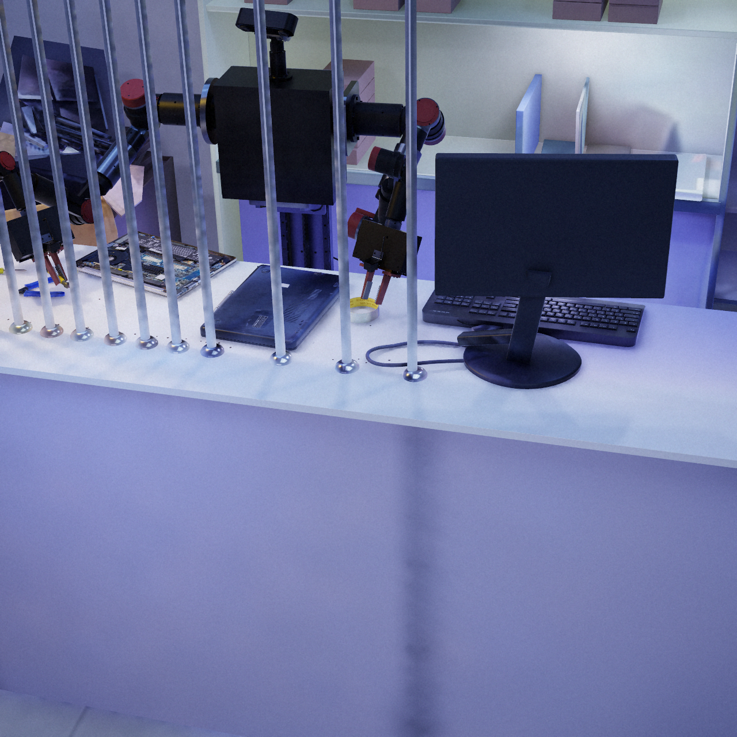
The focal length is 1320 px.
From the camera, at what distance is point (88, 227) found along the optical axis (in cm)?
379.6

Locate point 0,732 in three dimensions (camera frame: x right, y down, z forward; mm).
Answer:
(-923, 913, 3303)

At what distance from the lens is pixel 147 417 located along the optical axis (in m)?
2.84

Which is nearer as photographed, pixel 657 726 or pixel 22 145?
pixel 22 145

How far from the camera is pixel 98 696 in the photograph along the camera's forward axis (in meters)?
3.34

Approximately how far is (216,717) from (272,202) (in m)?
1.37

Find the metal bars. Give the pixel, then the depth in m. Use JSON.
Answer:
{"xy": [410, 25], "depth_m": 2.364}

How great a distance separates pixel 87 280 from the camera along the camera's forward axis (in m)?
3.16

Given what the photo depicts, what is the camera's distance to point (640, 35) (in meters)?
4.10

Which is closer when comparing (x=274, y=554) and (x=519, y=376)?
(x=519, y=376)

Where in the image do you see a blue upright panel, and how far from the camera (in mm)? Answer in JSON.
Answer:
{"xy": [524, 120], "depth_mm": 3979}

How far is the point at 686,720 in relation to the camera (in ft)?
9.41

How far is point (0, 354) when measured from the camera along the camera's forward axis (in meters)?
2.86

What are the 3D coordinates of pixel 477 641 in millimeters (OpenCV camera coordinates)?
(240, 605, 2914)

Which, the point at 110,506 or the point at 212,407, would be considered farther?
the point at 110,506

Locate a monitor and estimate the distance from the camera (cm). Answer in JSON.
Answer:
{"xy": [522, 220], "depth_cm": 251.0}

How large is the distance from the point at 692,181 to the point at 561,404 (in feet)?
5.33

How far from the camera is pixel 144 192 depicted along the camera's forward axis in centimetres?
418.3

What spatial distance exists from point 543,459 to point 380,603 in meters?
0.56

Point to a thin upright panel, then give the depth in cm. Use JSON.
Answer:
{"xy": [581, 106], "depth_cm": 397.6}

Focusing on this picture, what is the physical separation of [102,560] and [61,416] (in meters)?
0.40
